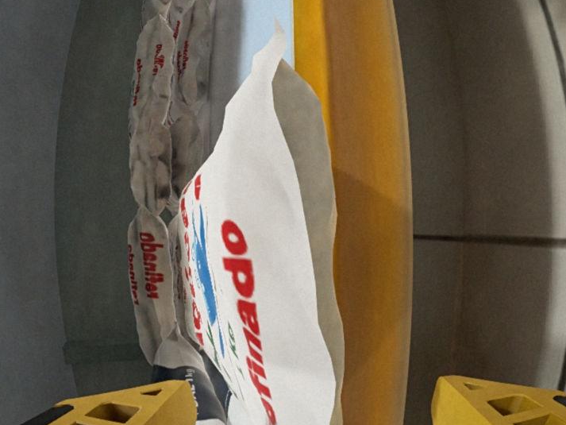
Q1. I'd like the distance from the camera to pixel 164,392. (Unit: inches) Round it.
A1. 3 inches

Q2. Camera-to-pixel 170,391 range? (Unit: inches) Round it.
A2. 3 inches

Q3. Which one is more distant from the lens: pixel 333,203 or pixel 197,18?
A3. pixel 197,18

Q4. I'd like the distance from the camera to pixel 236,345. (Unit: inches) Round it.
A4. 4 inches

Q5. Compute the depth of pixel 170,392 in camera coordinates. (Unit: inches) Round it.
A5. 3 inches

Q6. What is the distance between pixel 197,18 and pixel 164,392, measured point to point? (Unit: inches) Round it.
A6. 16 inches

